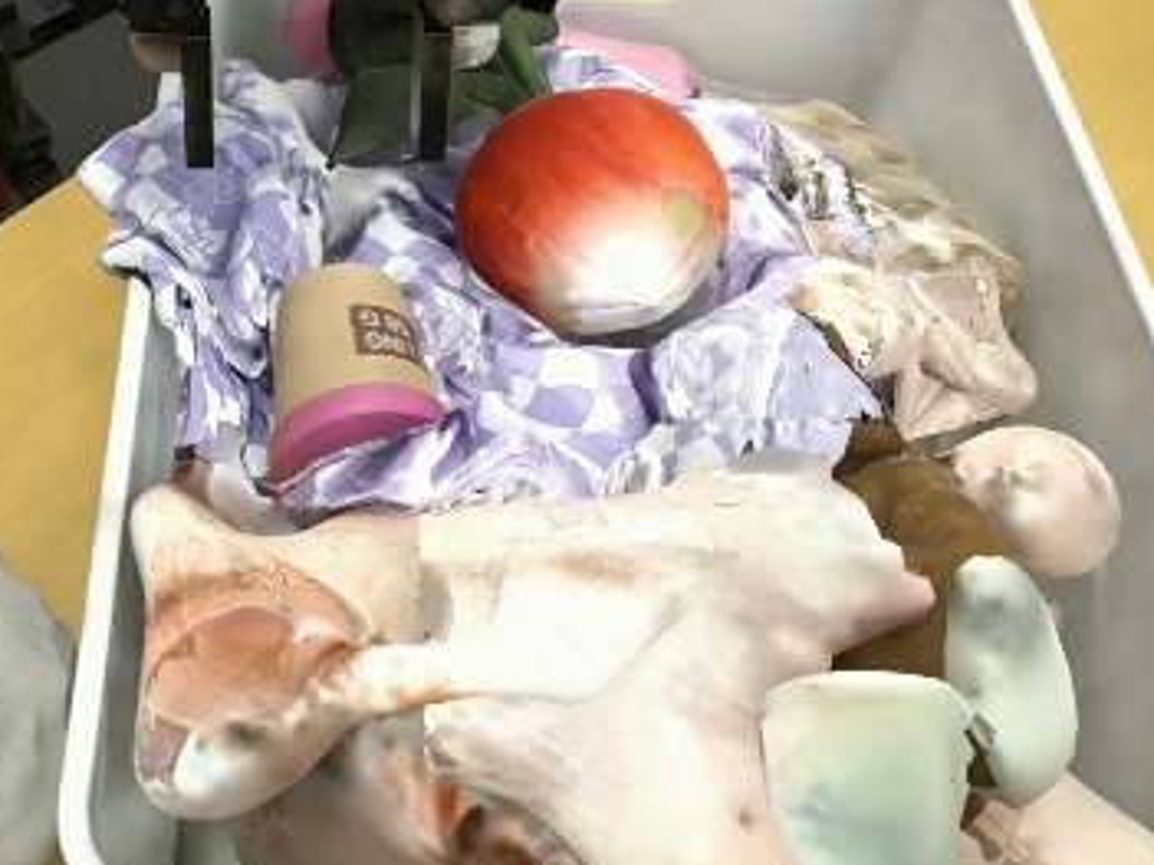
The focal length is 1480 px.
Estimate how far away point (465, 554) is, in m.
0.324
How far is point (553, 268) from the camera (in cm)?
41.0
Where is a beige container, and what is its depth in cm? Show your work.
Pixel: (317, 323)
Endpoints: (273, 350), (413, 324)
Size in the image = √((413 − 273)² + (350 − 324)²) = 142 px
Real size ≈ 3.9 cm
Distance from the camera = focal length × real size / size in the image = 1480 × 3.9 / 142 = 40.6 cm
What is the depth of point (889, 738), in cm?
29.4
